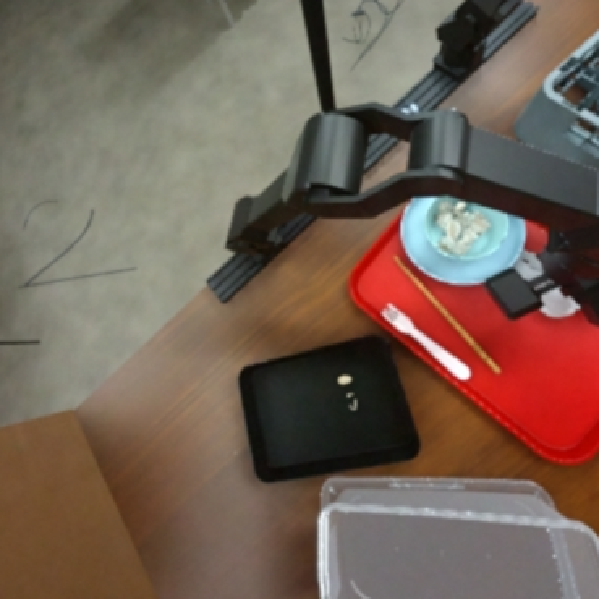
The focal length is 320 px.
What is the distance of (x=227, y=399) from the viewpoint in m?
0.634

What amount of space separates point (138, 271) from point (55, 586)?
1334mm

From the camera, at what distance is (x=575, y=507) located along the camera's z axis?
0.500 meters

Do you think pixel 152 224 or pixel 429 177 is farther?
pixel 152 224

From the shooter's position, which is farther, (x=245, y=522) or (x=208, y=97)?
(x=208, y=97)

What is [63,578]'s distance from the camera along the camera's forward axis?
0.531 meters

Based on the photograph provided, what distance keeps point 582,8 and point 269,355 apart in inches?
33.68

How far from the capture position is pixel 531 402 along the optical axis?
0.517 meters

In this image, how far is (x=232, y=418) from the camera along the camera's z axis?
2.060ft

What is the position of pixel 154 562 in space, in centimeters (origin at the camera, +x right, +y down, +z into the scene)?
(-26.2, 46.0, 63.7)

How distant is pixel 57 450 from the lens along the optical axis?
635 mm

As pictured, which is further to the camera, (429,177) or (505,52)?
(505,52)

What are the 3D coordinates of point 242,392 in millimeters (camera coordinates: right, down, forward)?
(-102, 155, 585)

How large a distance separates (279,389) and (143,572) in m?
0.399

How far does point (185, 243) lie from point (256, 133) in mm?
666

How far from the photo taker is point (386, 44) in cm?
142.8

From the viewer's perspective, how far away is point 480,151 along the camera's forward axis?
0.210 meters
